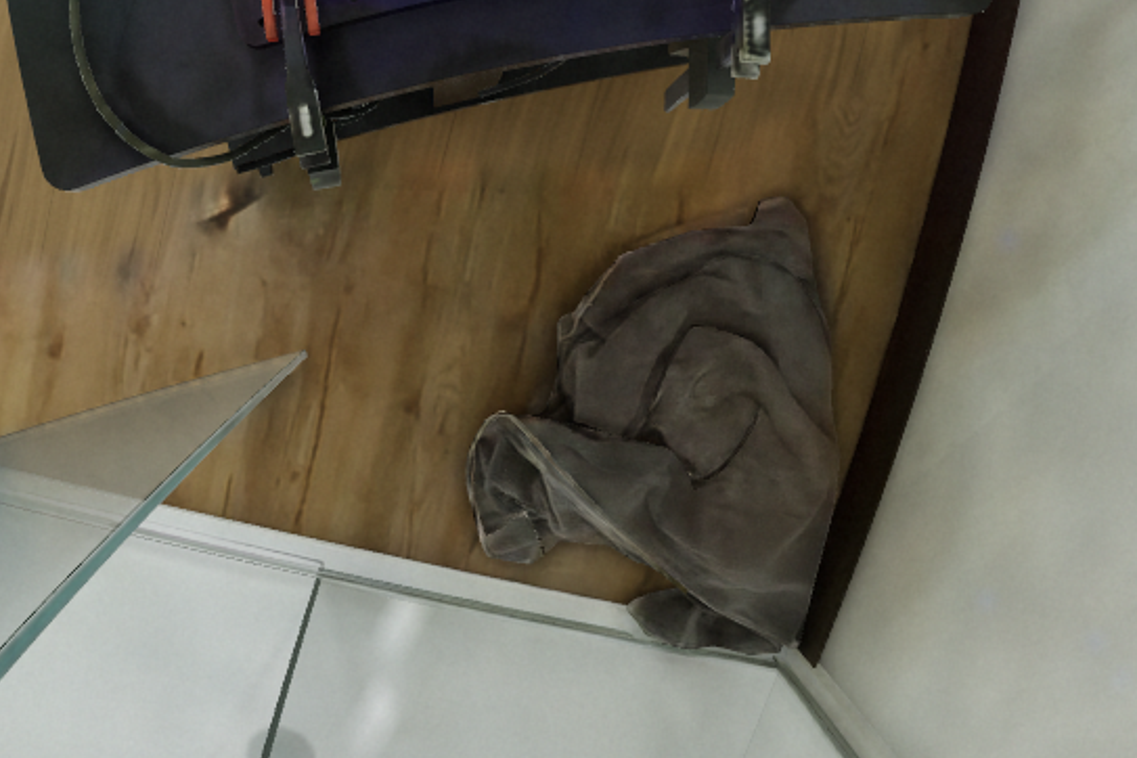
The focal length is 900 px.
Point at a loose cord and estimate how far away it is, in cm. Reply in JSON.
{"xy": [246, 149], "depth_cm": 46.7}
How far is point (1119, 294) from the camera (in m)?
0.810
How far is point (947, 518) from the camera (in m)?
1.073
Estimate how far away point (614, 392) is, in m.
1.180
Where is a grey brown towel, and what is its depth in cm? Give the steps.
Pixel: (729, 457)
Edge pixels: (636, 249), (665, 642)
Apparent size = √((665 - 636)² + (642 - 249)²) = 394 px
Physical size ≈ 57.0 cm
Depth = focal length × physical size / apparent size = 900 × 57.0 / 394 = 130.2 cm
